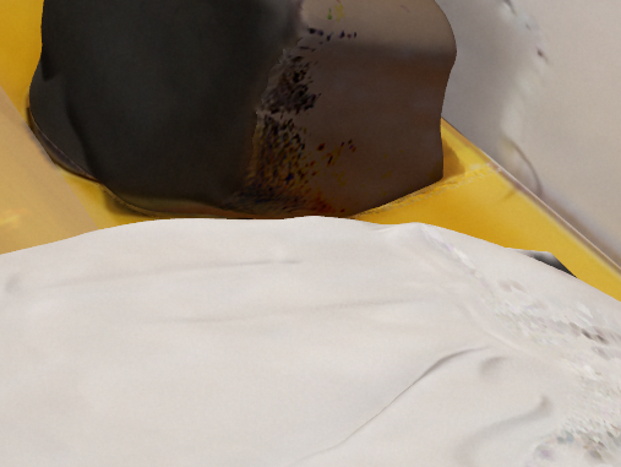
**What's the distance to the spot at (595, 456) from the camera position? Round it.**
Looking through the camera, the spot at (595, 456) is about 44 inches away.

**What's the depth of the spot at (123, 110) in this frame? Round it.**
The picture puts the spot at (123, 110) at a depth of 58 inches.

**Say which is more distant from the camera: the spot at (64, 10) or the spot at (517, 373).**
Of the two, the spot at (64, 10) and the spot at (517, 373), the farther is the spot at (64, 10).

